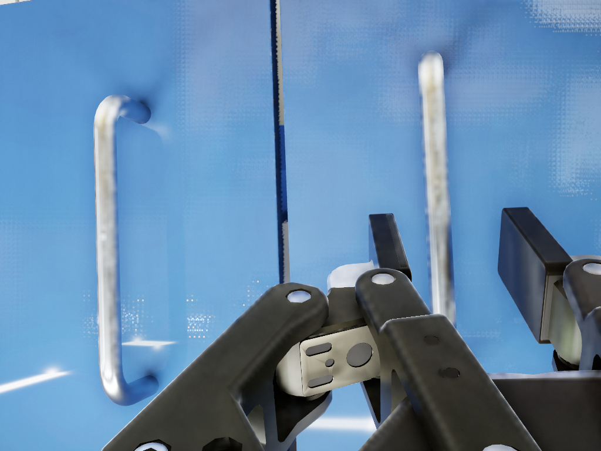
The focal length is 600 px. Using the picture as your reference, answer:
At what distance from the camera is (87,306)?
0.760 ft

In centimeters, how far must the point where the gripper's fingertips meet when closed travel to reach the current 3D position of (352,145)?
5.5

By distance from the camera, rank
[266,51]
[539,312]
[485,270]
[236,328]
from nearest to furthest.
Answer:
[236,328], [539,312], [485,270], [266,51]

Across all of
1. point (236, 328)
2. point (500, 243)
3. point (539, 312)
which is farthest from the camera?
point (500, 243)

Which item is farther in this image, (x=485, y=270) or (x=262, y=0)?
(x=262, y=0)

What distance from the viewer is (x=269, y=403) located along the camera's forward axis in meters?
0.109

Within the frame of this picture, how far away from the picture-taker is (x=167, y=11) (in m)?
0.229

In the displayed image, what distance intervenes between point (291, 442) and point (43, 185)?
0.544 feet

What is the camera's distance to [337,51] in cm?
21.3

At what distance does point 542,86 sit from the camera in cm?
19.7

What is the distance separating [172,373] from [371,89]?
0.125m

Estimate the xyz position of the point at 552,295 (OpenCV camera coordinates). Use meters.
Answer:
(0.057, 0.016, 0.136)

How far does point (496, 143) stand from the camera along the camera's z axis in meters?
0.199

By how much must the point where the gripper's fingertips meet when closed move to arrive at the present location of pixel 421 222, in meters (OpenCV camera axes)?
(-0.001, -0.006, 0.030)

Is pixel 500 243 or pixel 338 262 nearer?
pixel 500 243

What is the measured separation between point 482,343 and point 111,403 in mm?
137

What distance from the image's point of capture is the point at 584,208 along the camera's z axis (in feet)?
0.630

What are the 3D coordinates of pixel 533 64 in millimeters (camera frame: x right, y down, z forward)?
(76, -53, 197)

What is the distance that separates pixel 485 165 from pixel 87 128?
0.491 ft

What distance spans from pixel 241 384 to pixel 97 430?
0.155 m

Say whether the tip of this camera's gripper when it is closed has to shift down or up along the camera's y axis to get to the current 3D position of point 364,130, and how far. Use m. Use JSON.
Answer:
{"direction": "up", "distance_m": 0.038}

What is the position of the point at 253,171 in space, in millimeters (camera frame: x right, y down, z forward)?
(-17, -19, 218)

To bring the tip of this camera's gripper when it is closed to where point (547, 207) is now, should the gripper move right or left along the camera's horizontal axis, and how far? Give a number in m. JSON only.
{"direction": "right", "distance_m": 0.038}

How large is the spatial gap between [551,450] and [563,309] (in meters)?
0.053

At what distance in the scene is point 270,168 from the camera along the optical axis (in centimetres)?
21.7

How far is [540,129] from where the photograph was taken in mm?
196

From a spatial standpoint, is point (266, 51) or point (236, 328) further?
point (266, 51)
